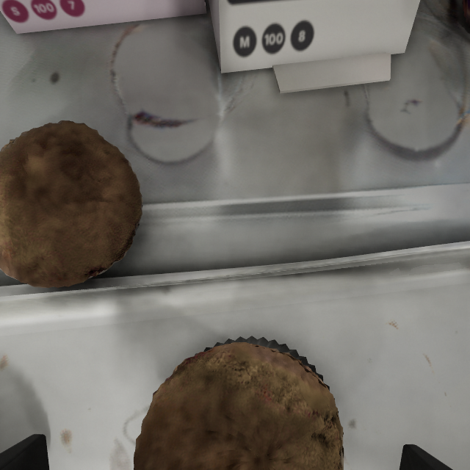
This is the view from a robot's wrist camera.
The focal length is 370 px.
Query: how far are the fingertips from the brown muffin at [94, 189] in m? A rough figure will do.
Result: 0.11
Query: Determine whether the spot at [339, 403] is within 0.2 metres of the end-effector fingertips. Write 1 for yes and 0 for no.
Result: 1
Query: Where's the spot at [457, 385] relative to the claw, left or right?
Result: right
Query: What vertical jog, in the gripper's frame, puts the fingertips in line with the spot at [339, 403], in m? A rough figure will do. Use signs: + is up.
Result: -0.04
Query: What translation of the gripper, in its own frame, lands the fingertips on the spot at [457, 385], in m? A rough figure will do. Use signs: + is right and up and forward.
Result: 0.11, -0.03, 0.07
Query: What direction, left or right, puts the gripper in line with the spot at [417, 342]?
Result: right
